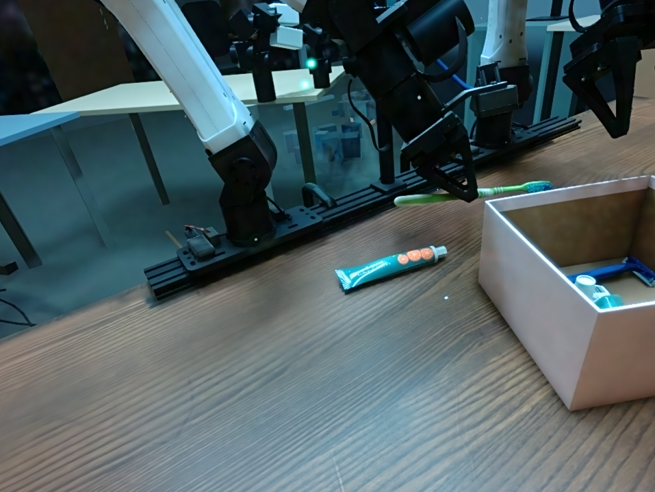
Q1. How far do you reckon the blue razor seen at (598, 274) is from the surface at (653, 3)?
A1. The distance is about 25.2 centimeters.

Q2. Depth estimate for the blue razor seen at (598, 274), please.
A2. It's roughly 43.9 centimeters from the lens.

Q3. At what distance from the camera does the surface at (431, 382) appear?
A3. Its depth is about 36.5 centimeters.

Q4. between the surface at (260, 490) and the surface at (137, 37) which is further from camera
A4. the surface at (137, 37)

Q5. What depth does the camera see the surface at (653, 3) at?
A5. About 34.8 centimeters.

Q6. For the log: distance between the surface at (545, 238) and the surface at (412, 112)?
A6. 20.3 centimeters

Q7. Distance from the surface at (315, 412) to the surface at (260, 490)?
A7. That's roughly 7.6 centimeters.

